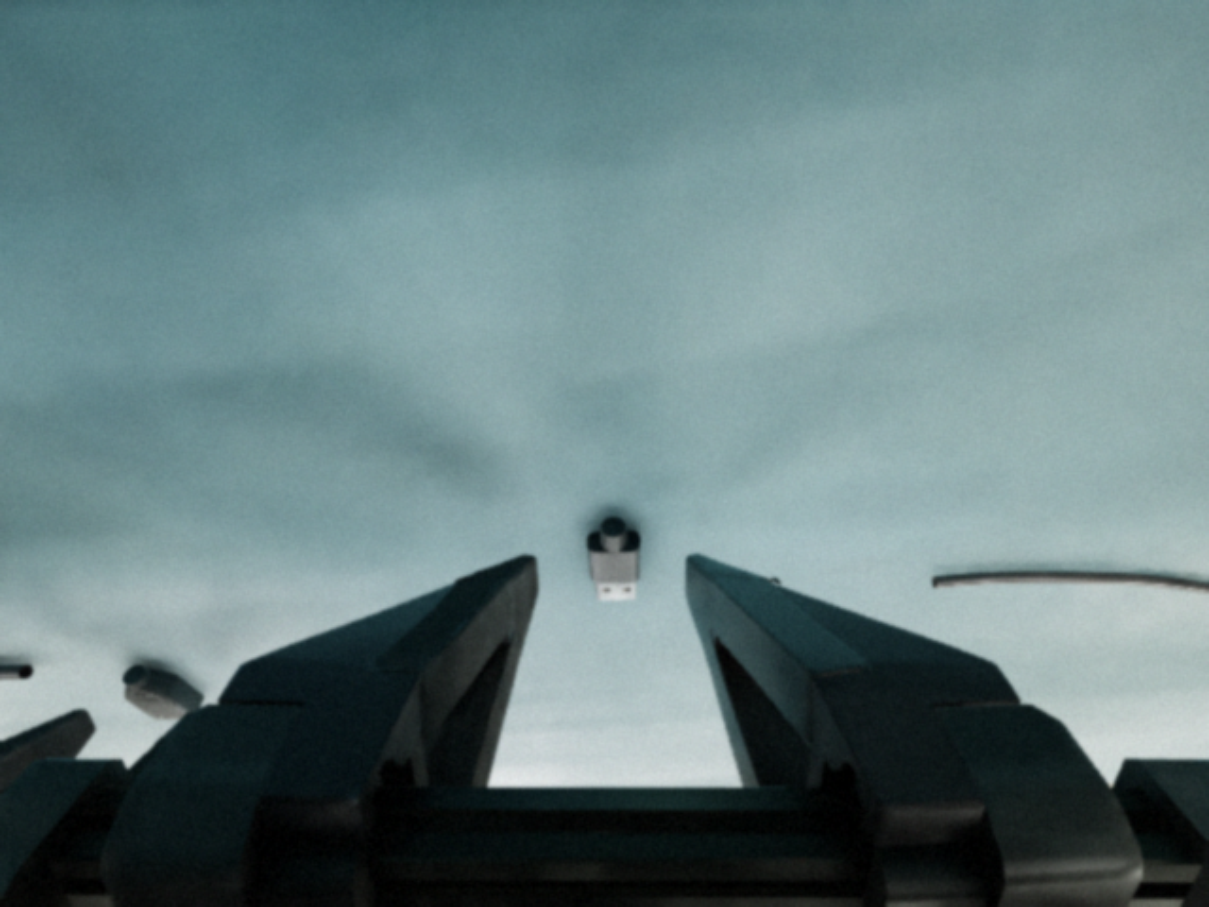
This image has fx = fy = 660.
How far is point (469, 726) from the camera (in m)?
0.125
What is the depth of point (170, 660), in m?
0.246
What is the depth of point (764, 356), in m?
0.131
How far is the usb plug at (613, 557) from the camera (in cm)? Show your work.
Actual size: about 1.4 cm
Opposite edges: (587, 559), (640, 556)
Apparent size = sqrt((640 - 587)^2 + (559 - 556)^2) = 53 px
Depth = focal length * actual size / apparent size = 660 * 1.4 / 53 = 17.4 cm
